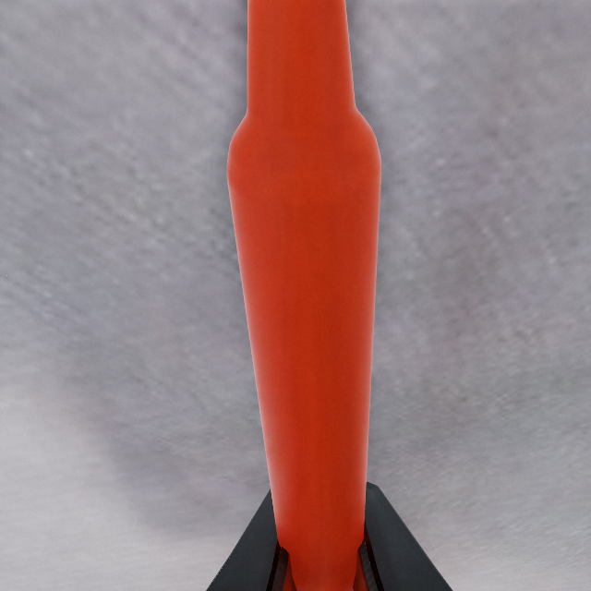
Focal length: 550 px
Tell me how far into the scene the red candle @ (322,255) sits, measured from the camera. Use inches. 1.6 inches
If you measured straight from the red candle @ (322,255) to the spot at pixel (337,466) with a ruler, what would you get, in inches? 1.1 inches
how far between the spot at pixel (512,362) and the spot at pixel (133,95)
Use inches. 2.7 inches
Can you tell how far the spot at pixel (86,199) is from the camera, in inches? 2.7 inches
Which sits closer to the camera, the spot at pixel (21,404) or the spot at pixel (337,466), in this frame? The spot at pixel (337,466)
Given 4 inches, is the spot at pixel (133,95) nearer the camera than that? Yes
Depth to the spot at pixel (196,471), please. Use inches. 4.2 inches
